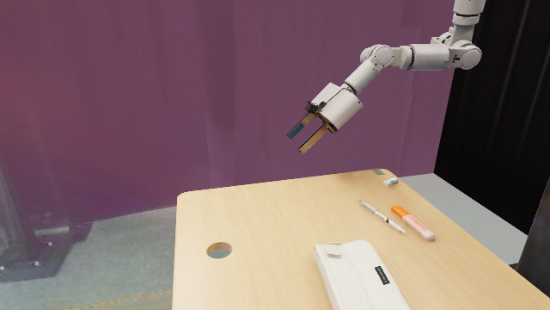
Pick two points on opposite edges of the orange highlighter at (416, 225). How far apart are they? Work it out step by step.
Physical size ≈ 7.8 cm
Endpoints: (404, 215), (433, 238)
Size in the image = sqrt((433 - 404)^2 + (238 - 215)^2) = 37 px
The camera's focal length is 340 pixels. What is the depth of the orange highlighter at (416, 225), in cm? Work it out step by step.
Depth = focal length * physical size / size in the image = 340 * 7.8 / 37 = 71.7 cm
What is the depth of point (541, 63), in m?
1.59
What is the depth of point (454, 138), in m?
2.15
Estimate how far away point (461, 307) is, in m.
0.53
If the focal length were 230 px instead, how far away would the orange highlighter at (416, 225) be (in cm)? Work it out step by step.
Depth = focal length * physical size / size in the image = 230 * 7.8 / 37 = 48.5 cm
